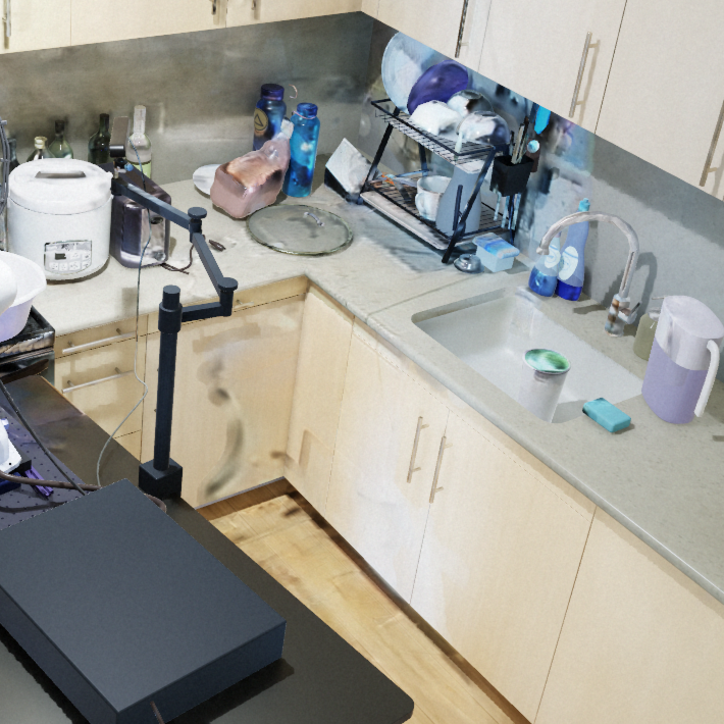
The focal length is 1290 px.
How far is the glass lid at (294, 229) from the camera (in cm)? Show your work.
Physical size ≈ 30.4 cm
Opposite edges: (247, 229), (351, 229)
Apparent size = 351 − 247 = 104 px
Distance from the camera = focal length × physical size / apparent size = 1290 × 30.4 / 104 = 377.1 cm
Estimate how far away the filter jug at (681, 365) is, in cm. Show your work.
Physical size ≈ 29.4 cm
Opposite edges: (668, 421), (698, 301)
Apparent size = √((698 − 668)² + (421 − 301)²) = 124 px
Distance from the camera = focal length × physical size / apparent size = 1290 × 29.4 / 124 = 305.9 cm
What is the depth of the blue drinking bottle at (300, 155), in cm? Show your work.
Physical size ≈ 28.6 cm
Opposite edges: (296, 197), (307, 103)
Apparent size = √((307 − 296)² + (197 − 103)²) = 95 px
Distance from the camera = focal length × physical size / apparent size = 1290 × 28.6 / 95 = 388.4 cm
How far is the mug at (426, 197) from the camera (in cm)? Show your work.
Physical size ≈ 12.8 cm
Opposite edges: (421, 215), (435, 175)
Apparent size = √((435 − 421)² + (215 − 175)²) = 42 px
Distance from the camera = focal length × physical size / apparent size = 1290 × 12.8 / 42 = 393.1 cm
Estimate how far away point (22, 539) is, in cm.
233.2
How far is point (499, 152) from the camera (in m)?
3.62
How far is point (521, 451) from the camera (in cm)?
302.4
